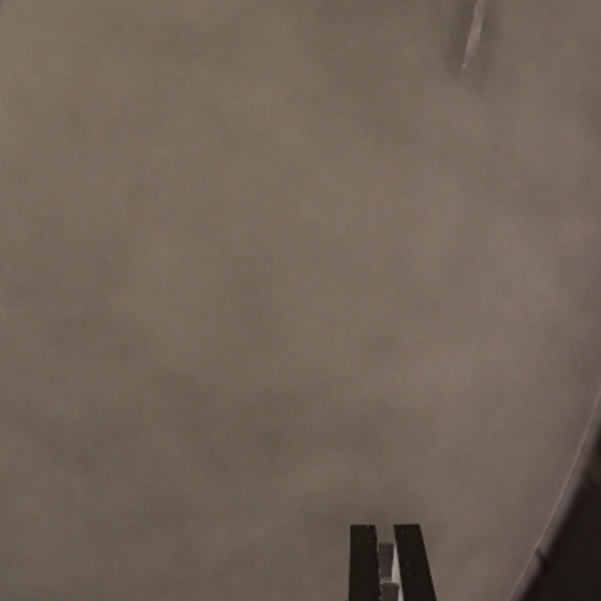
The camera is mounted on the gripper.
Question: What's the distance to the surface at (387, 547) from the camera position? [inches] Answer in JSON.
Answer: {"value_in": 4}

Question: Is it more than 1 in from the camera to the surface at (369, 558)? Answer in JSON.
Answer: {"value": true}

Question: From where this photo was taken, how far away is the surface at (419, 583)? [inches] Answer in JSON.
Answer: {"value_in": 3}

